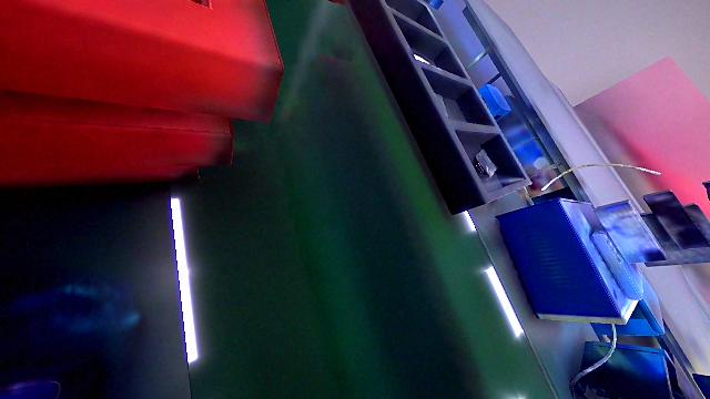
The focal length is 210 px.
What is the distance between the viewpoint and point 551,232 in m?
0.322

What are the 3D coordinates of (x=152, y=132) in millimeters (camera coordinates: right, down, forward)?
(-90, -30, 92)

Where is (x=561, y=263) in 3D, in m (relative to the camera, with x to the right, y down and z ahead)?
(0.313, 0.096, 0.311)

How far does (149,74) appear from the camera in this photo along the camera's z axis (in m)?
0.069

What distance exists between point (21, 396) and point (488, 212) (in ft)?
1.623

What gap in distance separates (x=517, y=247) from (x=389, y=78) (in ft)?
1.226

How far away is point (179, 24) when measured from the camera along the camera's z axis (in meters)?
0.064

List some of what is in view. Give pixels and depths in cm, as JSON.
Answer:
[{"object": "blue box", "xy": [561, 235], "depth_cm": 31.2}, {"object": "black compartment tray", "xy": [415, 78], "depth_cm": 32.9}]

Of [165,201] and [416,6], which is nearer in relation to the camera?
[165,201]

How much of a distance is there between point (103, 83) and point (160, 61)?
21mm

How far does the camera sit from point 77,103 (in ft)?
0.265

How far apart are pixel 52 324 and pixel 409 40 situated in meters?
0.580

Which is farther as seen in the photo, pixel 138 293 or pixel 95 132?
pixel 138 293

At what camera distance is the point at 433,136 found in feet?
1.058

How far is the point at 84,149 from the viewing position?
0.291 feet

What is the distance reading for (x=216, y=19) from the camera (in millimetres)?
73

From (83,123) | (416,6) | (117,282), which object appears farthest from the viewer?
(416,6)

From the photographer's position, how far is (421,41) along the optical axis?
0.443 metres
